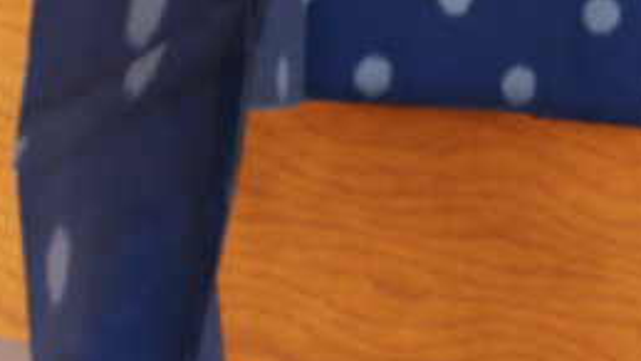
**Question:** Would you say the spot at pixel column 169, row 270 lies more than 400 millimeters from where the camera is?
(A) No
(B) Yes
**Answer:** A

**Question:** Need the closer of the spot at pixel column 63, row 174 and the spot at pixel column 248, row 325 to the camera.
(A) the spot at pixel column 63, row 174
(B) the spot at pixel column 248, row 325
**Answer:** A

**Question:** Find the distance between the spot at pixel column 169, row 270 and the spot at pixel column 372, row 161.
(A) 450 millimeters
(B) 893 millimeters
(C) 227 millimeters
(D) 114 millimeters
**Answer:** C

**Question:** Depth reading at the spot at pixel column 372, row 161?
(A) 785 millimeters
(B) 397 millimeters
**Answer:** B

**Question:** Estimate the camera's range to the spot at pixel column 120, row 354.
(A) 169 millimeters
(B) 83 millimeters
**Answer:** A

**Question:** From this vantage point, how far off is the spot at pixel column 382, row 102?
(A) 381 millimeters
(B) 90 millimeters
(C) 186 millimeters
(D) 782 millimeters
**Answer:** A

**Question:** depth from camera for the spot at pixel column 219, row 226
(A) 286 millimeters
(B) 171 millimeters
**Answer:** B

**Question:** Please determine how far apart the spot at pixel column 219, row 226 and the spot at pixel column 63, row 174 are.
(A) 16 millimeters
(B) 4 millimeters
(C) 32 millimeters
(D) 8 millimeters
**Answer:** C

